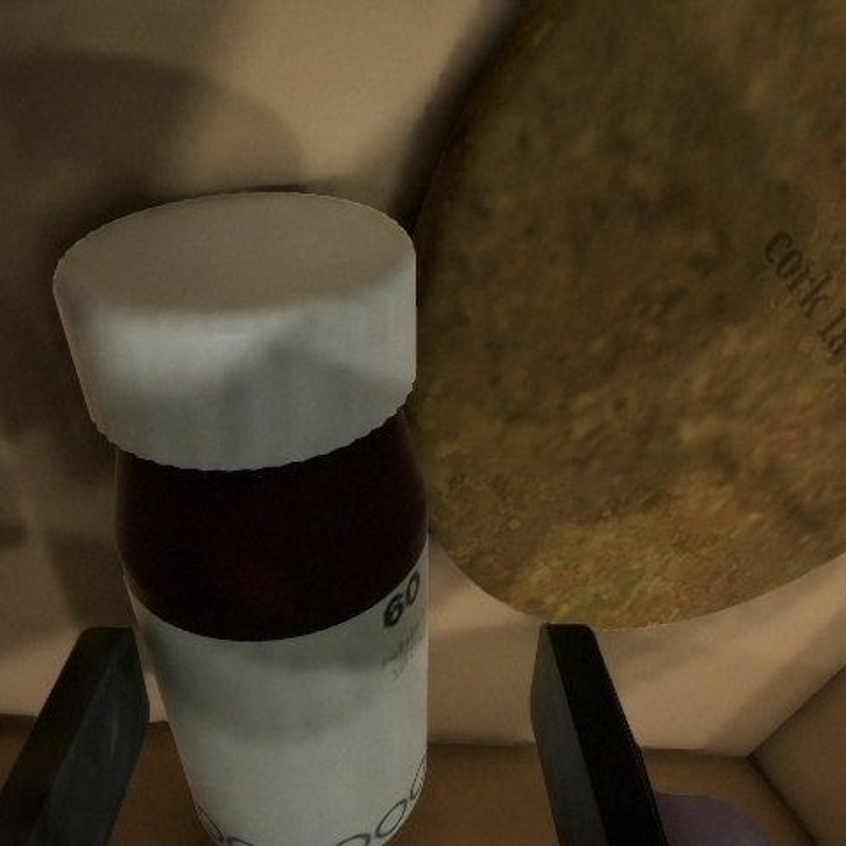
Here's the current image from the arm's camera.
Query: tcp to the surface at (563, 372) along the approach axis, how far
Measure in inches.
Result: 1.5in.
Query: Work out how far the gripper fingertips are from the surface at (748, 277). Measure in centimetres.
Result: 10.2cm.
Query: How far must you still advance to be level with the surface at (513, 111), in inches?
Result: 1.0in.
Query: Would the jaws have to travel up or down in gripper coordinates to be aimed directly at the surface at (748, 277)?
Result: Up.
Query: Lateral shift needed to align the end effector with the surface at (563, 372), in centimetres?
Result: Right 4.1cm.
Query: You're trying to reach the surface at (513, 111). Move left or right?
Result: Right.
